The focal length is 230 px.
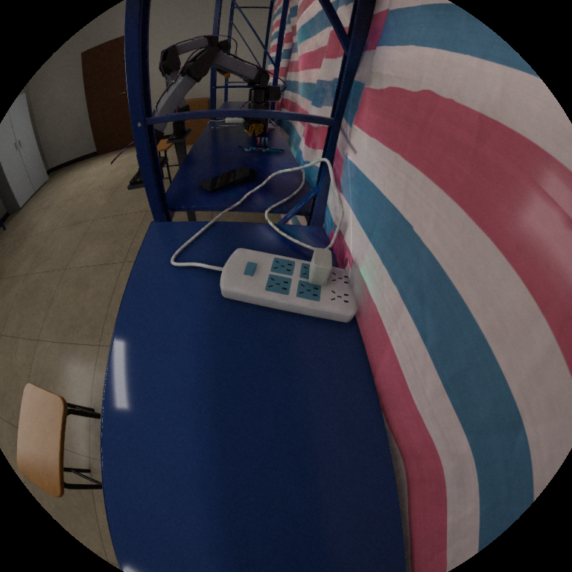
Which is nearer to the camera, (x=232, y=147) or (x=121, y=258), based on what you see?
(x=232, y=147)

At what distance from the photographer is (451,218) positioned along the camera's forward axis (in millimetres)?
150

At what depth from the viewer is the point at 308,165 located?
403 millimetres

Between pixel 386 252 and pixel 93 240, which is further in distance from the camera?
pixel 93 240

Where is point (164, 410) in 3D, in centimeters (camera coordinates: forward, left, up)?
(23.0, 15.6, -15.9)

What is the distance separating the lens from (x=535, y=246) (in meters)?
0.079

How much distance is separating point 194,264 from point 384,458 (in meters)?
0.419

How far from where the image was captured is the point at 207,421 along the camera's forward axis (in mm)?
233

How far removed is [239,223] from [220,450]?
41.3 centimetres

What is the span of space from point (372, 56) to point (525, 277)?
1.047 feet

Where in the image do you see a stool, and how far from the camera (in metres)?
[57, 401], 0.358 metres

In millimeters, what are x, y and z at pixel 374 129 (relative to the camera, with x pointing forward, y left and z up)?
(221, -110, 194)

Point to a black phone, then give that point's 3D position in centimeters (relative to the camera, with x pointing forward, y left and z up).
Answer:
[240,173], at (58.5, 13.1, 32.3)

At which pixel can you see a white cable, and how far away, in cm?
(183, 264), 36.9 cm

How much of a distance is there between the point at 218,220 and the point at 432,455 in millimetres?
1709

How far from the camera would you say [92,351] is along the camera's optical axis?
2.838 ft

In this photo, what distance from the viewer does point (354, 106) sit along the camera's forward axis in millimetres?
248

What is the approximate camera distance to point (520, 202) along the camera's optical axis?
0.278 ft

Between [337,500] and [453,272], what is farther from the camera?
[337,500]

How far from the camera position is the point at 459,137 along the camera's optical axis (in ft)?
0.395
